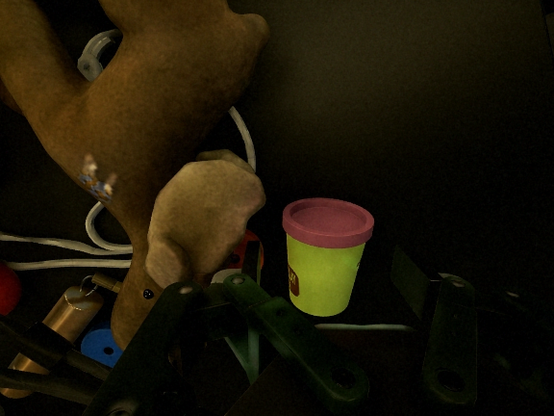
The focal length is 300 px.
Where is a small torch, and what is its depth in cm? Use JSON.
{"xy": [78, 309], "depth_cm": 18.1}
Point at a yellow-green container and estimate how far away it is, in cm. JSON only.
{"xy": [329, 287], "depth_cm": 16.0}
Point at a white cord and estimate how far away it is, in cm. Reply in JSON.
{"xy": [59, 243], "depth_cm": 18.4}
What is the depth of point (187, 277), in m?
0.128
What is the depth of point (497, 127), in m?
0.178
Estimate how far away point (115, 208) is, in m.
0.137
